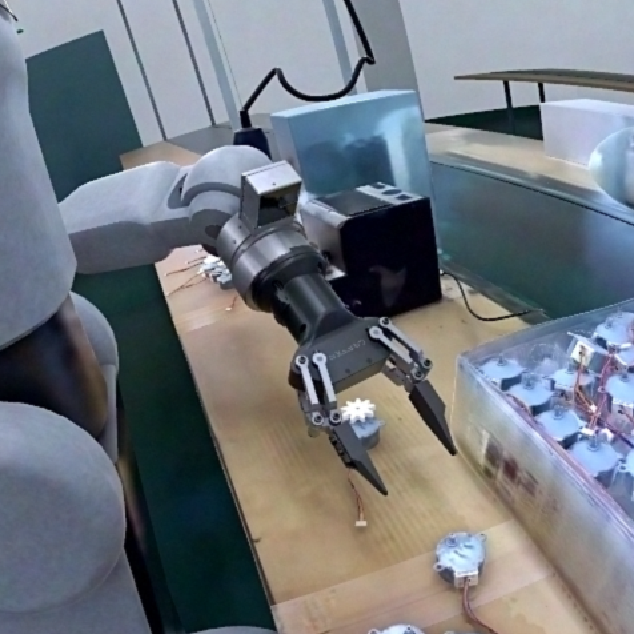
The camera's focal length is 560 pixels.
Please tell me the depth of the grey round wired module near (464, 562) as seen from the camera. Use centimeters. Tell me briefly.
35.4 centimetres from the camera.
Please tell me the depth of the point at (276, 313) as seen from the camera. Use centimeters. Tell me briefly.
45.0 centimetres from the camera.
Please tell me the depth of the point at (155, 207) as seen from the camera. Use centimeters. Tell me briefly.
51.2 centimetres from the camera.
